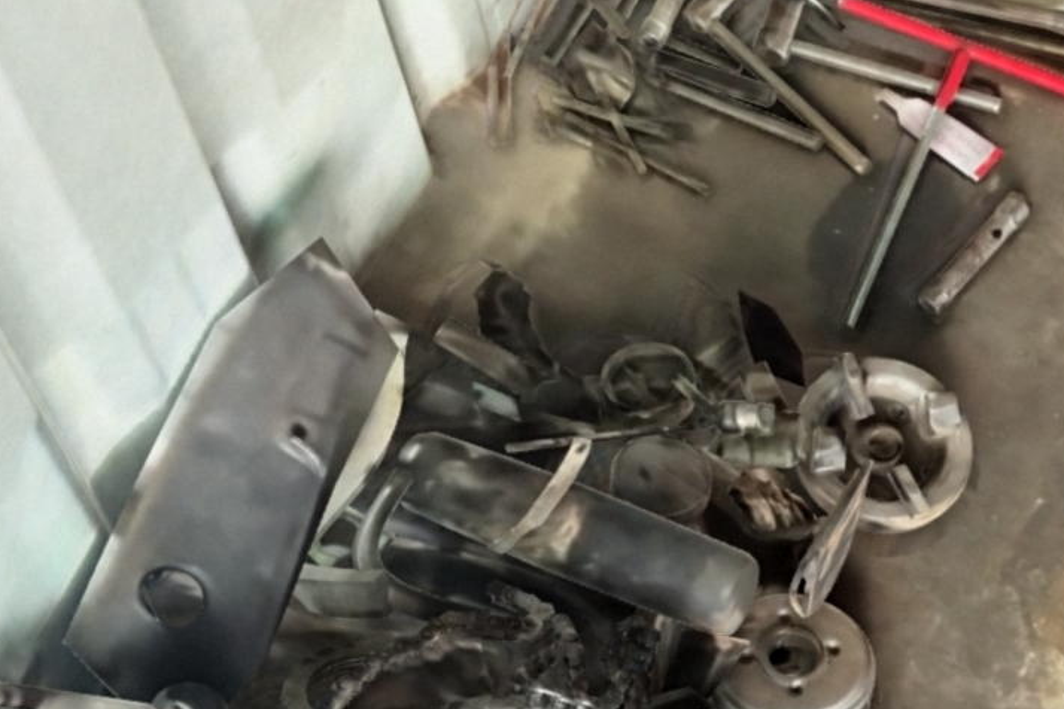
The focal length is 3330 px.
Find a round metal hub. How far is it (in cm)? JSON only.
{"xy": [929, 432], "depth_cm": 212.7}
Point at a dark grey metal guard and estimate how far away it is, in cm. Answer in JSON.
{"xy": [221, 463], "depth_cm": 201.3}
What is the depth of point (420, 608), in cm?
204.0
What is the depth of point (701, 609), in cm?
201.1
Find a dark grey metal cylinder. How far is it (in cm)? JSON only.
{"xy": [723, 593], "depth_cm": 200.6}
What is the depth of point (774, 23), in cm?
232.9
